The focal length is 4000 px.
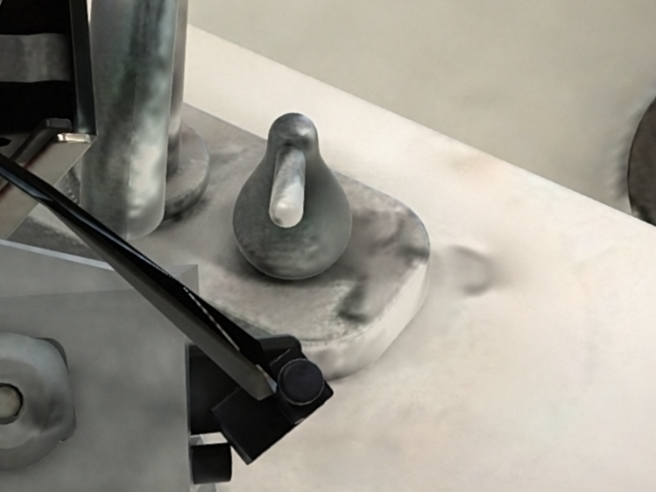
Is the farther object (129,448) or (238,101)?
(238,101)

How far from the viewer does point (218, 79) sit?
1082 millimetres

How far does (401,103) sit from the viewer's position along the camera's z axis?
5.625 ft

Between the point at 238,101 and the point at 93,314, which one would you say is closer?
the point at 93,314

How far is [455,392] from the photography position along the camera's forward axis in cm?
100.5

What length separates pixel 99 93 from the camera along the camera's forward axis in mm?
897

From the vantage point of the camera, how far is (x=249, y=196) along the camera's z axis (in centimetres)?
100.1

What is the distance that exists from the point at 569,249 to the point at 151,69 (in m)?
0.182

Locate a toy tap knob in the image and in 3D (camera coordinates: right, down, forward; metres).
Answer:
(294, 185), at (-0.008, -0.015, 0.976)

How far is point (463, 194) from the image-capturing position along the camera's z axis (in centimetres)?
105.3

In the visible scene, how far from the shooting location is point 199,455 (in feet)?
2.122

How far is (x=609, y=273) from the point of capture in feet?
3.393

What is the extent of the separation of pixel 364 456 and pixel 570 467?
0.051m

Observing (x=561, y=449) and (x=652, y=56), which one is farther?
(x=652, y=56)

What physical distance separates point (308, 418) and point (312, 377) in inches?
14.41

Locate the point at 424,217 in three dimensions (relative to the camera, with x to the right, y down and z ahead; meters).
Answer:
(0.025, -0.007, 1.047)

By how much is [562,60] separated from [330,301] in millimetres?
742

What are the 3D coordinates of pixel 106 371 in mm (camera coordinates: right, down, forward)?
(-35, 20, 633)
